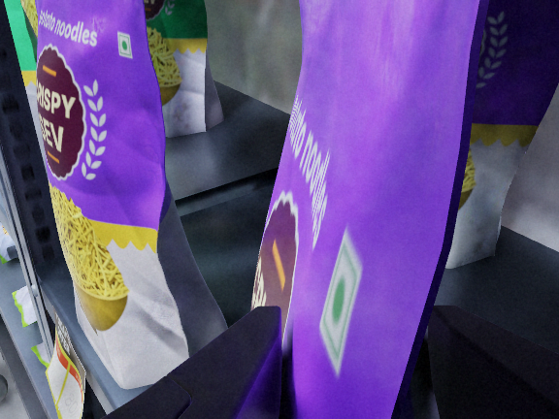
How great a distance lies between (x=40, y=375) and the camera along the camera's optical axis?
0.981 meters

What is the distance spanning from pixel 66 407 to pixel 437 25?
1.719ft

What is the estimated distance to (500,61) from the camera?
485mm

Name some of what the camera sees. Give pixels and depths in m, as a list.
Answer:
- purple snack bag (79, 66): 0.367 m
- price tag (64, 388): 0.516 m

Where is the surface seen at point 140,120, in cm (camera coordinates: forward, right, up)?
(35.6, -7.7, 4.9)

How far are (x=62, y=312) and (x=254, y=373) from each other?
1.606ft

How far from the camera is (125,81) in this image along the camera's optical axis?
0.348m

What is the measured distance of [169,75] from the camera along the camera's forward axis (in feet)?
2.679

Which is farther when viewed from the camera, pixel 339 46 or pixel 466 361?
pixel 339 46

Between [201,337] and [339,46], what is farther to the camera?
[201,337]

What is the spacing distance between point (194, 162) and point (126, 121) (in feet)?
1.293

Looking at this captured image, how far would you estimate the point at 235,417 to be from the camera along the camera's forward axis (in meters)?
0.065

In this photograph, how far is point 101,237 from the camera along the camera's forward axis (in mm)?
399

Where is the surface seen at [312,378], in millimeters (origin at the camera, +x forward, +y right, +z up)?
(74, 4, -19)

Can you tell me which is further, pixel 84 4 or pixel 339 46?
pixel 84 4

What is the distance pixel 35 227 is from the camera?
0.593m

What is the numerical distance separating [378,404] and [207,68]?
2.640 feet

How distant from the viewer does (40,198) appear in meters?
0.586
